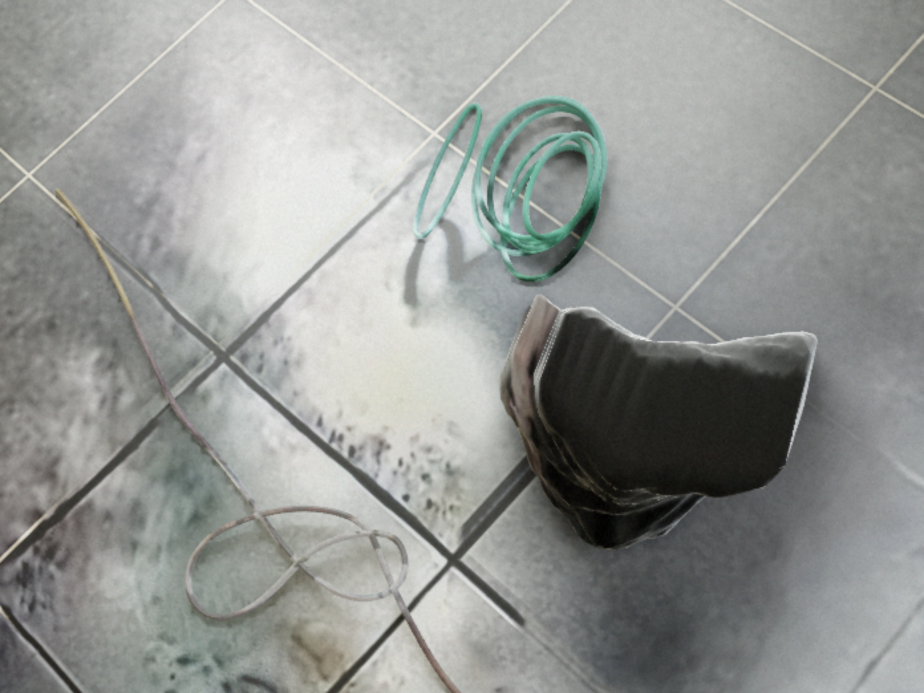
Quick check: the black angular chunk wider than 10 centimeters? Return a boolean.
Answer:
True
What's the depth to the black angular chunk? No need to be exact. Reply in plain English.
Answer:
The black angular chunk is at a depth of 109 centimeters.
